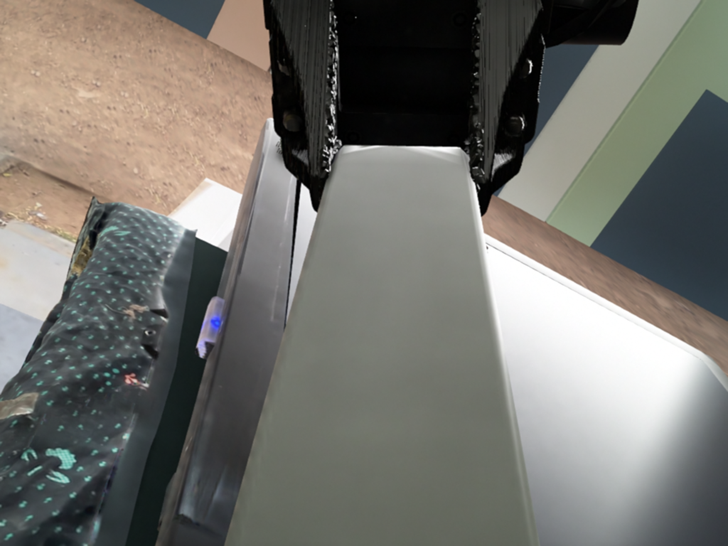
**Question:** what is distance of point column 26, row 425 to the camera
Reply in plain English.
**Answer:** Approximately 0.406 m.

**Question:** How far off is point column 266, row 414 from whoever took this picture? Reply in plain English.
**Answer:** Estimated at 0.133 m.

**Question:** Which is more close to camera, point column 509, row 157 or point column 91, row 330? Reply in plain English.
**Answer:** Point column 509, row 157 is nearer.

